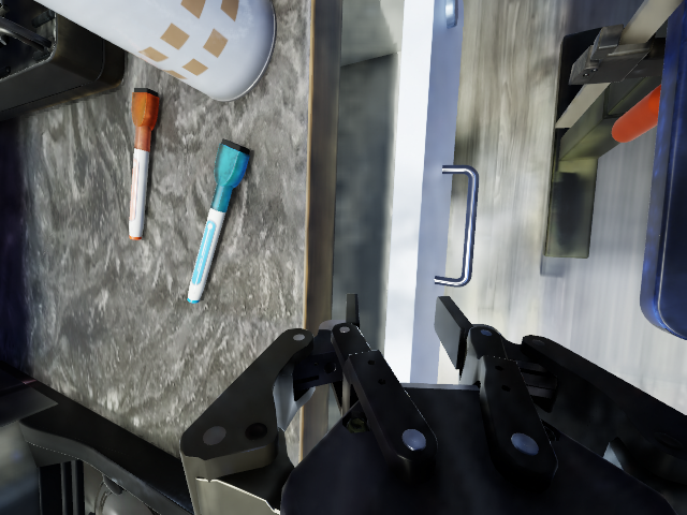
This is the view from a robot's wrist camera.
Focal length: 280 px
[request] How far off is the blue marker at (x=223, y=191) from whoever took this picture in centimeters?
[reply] The camera sees the blue marker at (x=223, y=191) at a depth of 18.6 cm.
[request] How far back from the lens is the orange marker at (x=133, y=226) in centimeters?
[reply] The z-distance from the camera to the orange marker at (x=133, y=226) is 23.3 cm.
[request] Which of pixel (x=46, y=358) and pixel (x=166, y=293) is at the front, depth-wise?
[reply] Between pixel (x=46, y=358) and pixel (x=166, y=293), the one closer to the camera is pixel (x=166, y=293).
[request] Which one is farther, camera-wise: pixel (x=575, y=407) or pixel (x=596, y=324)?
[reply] Measured from the camera, the farther of pixel (x=575, y=407) and pixel (x=596, y=324) is pixel (x=596, y=324).
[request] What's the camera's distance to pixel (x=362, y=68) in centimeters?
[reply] Pixel (x=362, y=68) appears at a camera distance of 34.3 cm.
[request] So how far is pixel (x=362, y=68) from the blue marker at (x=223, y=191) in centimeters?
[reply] The actual distance between pixel (x=362, y=68) and the blue marker at (x=223, y=191) is close to 26.6 cm.
